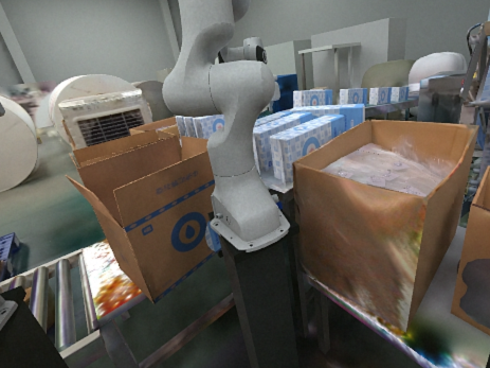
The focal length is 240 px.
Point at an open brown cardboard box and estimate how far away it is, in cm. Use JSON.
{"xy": [160, 202], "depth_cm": 78.3}
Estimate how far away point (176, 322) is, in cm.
126.5
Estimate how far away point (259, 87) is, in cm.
49.7
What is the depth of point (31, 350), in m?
0.512
